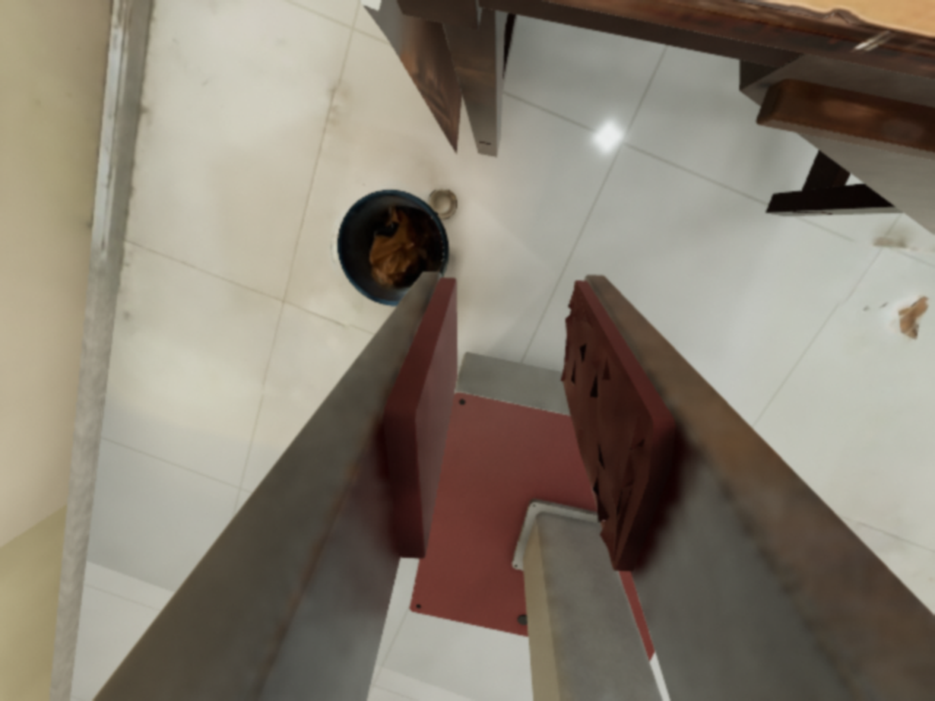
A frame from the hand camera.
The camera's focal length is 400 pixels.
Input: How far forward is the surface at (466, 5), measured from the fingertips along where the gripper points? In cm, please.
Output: The surface at (466, 5) is 20.7 centimeters ahead.
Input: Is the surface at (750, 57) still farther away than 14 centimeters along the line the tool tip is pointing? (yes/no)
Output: Yes
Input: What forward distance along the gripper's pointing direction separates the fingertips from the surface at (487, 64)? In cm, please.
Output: Close to 40.9 centimeters.
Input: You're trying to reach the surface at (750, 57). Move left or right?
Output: The surface at (750, 57)? right.
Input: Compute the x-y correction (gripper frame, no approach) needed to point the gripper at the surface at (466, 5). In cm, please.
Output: You'd move 2.3 centimeters left and 9.8 centimeters up.
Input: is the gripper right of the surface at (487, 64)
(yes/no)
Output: Yes
